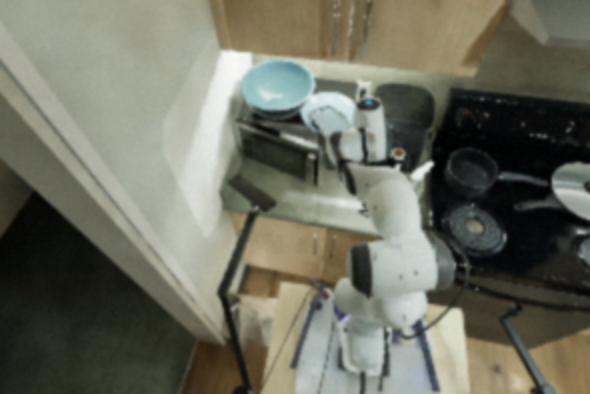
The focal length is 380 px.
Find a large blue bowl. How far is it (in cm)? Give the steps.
Location: (261, 83)
Edge pixels: (240, 90), (313, 90)
Apparent span = 313 - 240 = 73 px
Physical span: about 29.8 cm
Depth = focal length * physical span / apparent span = 380 * 29.8 / 73 = 155.1 cm
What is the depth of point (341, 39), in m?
1.205
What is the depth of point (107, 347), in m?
2.165
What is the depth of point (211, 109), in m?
1.362
